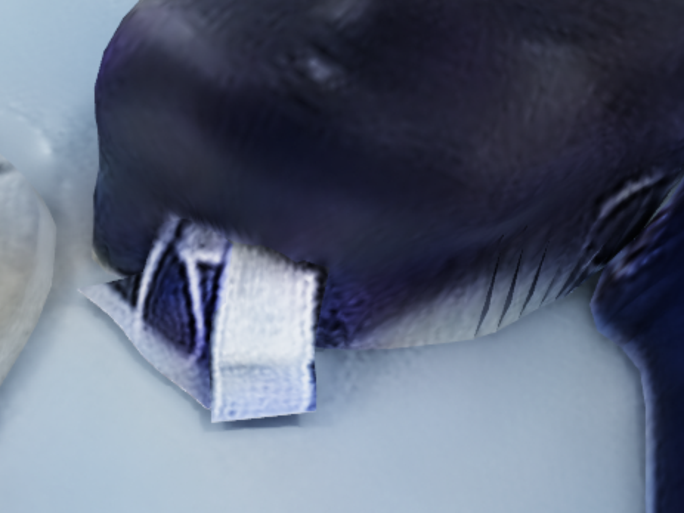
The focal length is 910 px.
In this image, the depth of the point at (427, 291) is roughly 40.5 centimetres.
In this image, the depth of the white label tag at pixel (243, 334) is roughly 36.0 centimetres.
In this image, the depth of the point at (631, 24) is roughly 36.4 centimetres.
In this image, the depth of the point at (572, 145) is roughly 36.9 centimetres.
